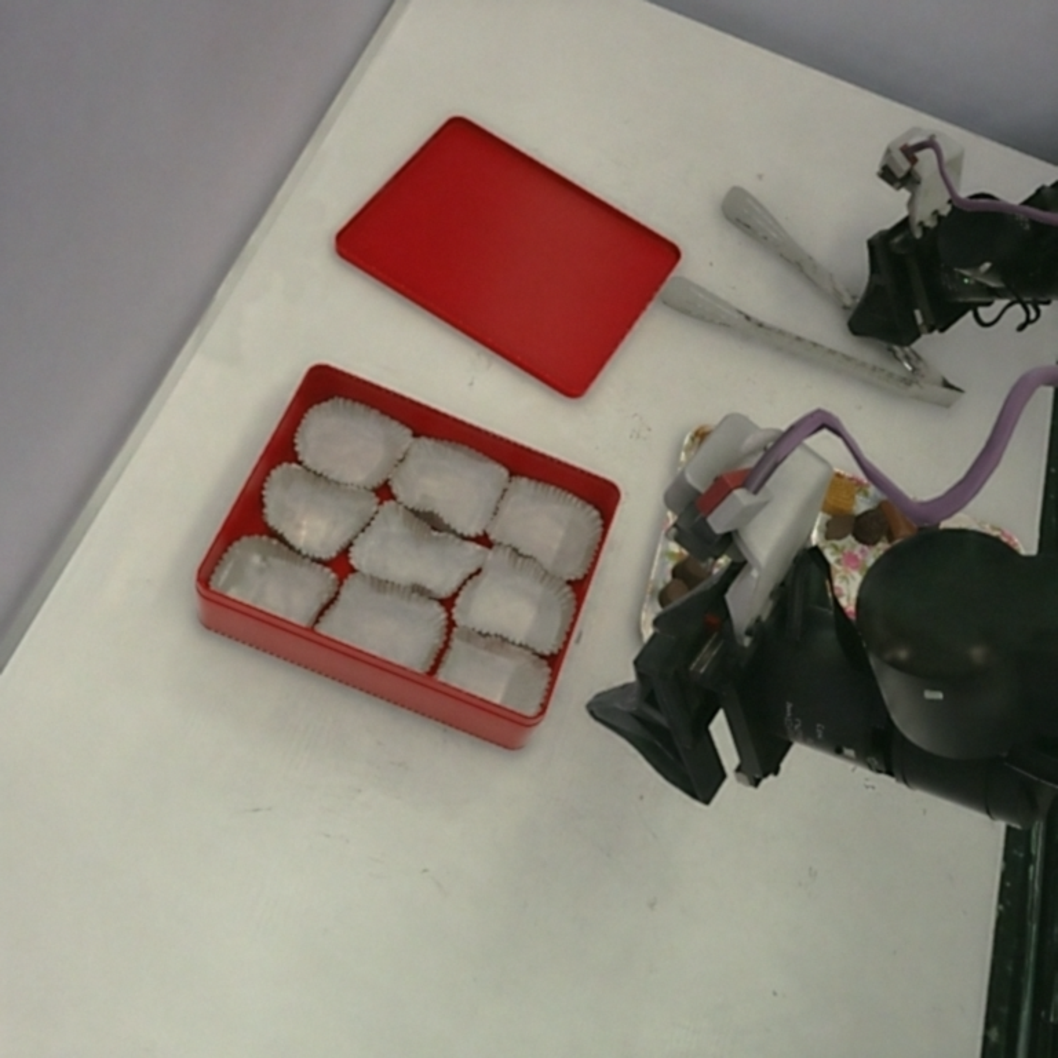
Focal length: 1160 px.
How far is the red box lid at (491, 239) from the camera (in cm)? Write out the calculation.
True size ~ 25.2 cm
Edges: (390, 177), (633, 328)
Size in pixels = sqrt((633 - 390)**2 + (328 - 177)**2) = 286 px
Distance = focal length * true size / size in pixels = 1160 * 25.2 / 286 = 102.2 cm
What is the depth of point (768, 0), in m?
1.228
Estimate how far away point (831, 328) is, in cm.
104.7
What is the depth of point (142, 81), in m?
0.664
